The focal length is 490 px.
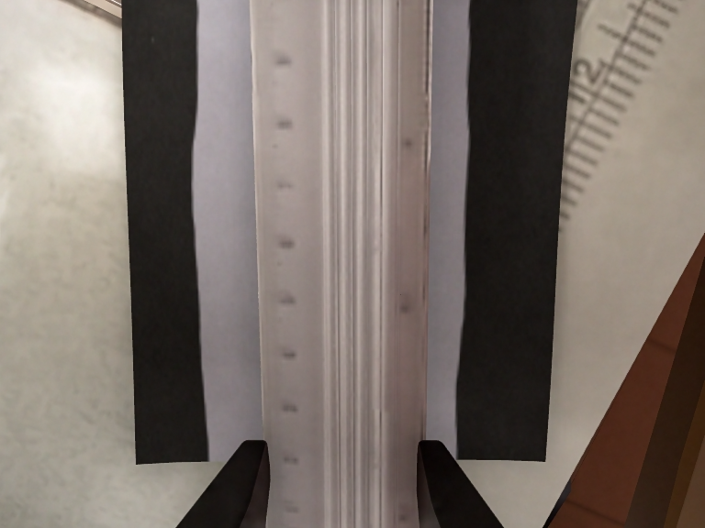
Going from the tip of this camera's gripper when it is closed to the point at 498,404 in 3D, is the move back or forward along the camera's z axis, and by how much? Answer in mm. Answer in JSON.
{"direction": "forward", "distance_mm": 18}

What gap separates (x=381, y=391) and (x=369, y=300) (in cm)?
1.7

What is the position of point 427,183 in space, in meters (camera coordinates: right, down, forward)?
(0.013, -0.014, 0.083)

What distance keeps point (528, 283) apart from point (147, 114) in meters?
0.089

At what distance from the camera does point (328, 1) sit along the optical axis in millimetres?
78

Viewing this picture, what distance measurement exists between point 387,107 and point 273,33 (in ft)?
0.073

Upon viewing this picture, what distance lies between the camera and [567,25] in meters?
0.101

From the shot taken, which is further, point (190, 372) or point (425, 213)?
point (190, 372)

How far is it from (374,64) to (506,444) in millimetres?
85

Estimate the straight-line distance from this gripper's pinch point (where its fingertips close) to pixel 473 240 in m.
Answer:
0.053

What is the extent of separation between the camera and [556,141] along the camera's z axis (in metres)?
0.103

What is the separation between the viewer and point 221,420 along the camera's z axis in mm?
110

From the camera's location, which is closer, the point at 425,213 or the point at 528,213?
the point at 425,213

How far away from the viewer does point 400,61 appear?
0.080m

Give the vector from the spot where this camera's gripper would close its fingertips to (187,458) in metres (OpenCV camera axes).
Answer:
(-0.033, 0.008, 0.019)

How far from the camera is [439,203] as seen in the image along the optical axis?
105mm

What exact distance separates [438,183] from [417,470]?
5.7 cm

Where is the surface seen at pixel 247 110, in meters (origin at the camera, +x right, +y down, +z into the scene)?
(-0.022, -0.032, 0.103)

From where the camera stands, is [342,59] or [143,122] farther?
[143,122]

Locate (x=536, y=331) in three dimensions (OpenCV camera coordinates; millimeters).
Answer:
(40, 15, 106)

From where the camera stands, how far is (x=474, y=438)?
0.110 m

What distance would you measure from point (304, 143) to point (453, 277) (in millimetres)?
45

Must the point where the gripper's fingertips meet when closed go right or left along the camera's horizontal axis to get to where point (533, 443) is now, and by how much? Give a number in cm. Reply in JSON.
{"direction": "right", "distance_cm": 4.4}

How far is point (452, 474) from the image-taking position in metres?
0.078

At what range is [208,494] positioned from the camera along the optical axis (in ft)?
0.244
